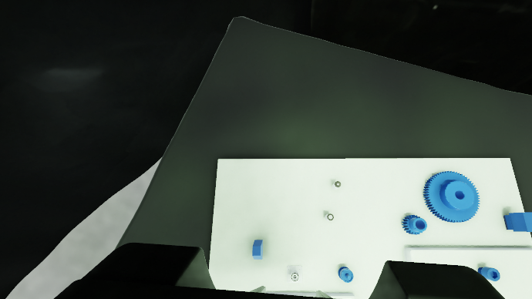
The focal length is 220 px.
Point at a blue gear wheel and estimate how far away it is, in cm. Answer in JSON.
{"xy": [459, 200], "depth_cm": 25.6}
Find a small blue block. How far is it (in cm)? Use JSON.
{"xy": [515, 222], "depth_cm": 25.3}
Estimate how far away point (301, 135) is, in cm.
30.9
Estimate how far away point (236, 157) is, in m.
0.302
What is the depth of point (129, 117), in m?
0.767
